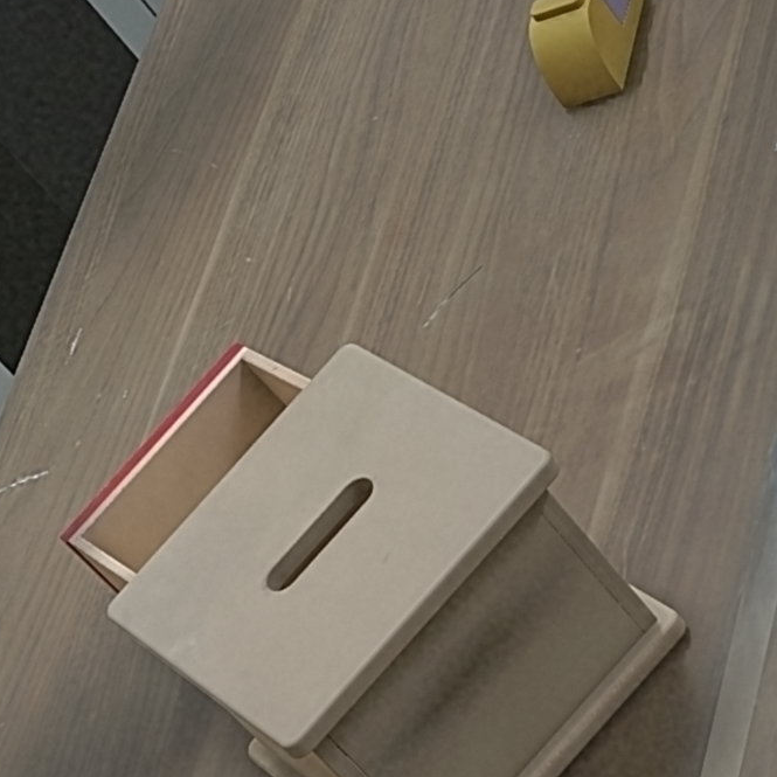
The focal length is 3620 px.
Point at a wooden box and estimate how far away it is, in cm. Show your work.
Location: (439, 750)
Edge pixels: (239, 460), (572, 760)
Apparent size = sqrt((572 - 239)^2 + (760 - 460)^2) = 448 px
Actual size: about 18.3 cm
Depth = focal length * actual size / apparent size = 3620 * 18.3 / 448 = 147.9 cm
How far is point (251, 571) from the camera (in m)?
1.42
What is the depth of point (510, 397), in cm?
157.6
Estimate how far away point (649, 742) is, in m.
1.40
